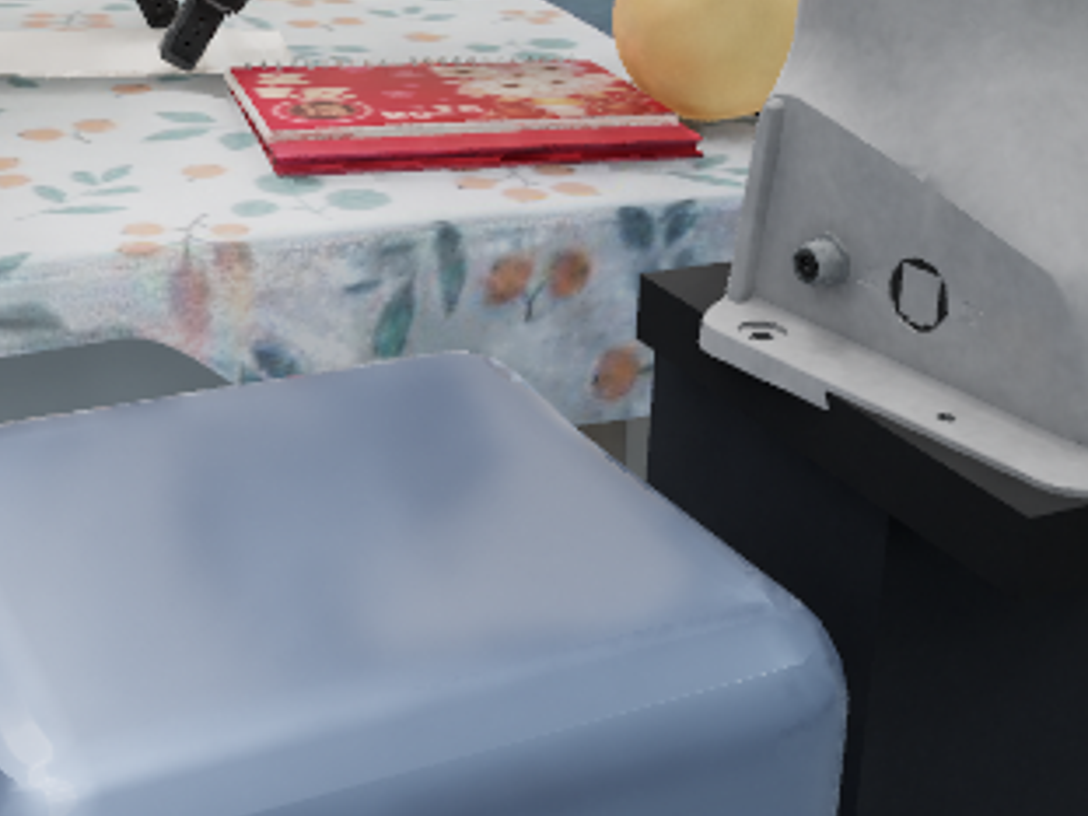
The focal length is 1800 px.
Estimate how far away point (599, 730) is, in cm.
39.5
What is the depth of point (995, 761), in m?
0.618
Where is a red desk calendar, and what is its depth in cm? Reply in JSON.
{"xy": [575, 96], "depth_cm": 93.9}
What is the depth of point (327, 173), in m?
0.837
